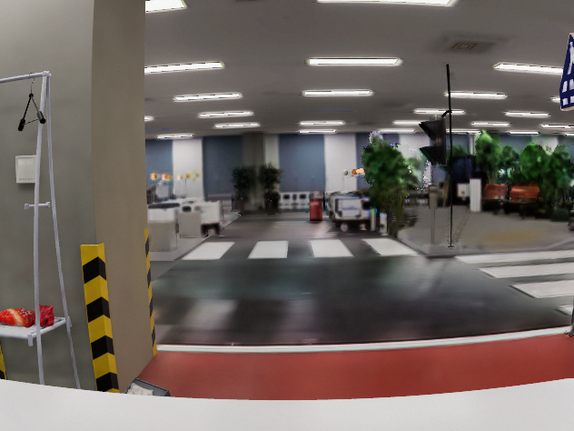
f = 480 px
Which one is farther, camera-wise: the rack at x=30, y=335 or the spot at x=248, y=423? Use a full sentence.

Of the rack at x=30, y=335 and the spot at x=248, y=423, the camera is farther from the rack at x=30, y=335.

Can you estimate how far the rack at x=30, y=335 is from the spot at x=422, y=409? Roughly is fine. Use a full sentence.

distance from the spot at x=422, y=409 to the rack at x=30, y=335 is roughly 173 centimeters

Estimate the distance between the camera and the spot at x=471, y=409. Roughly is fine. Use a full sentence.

Measured from the camera, the spot at x=471, y=409 is 50 centimeters away.

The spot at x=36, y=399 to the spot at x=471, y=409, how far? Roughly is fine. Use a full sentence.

The straight-line distance between the spot at x=36, y=399 and the spot at x=471, y=409 is 53 centimeters.

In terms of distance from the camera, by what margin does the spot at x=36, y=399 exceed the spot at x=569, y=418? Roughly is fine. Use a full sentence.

In this image, the spot at x=36, y=399 is behind the spot at x=569, y=418 by roughly 7 centimeters.

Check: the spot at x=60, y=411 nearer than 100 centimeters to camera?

yes

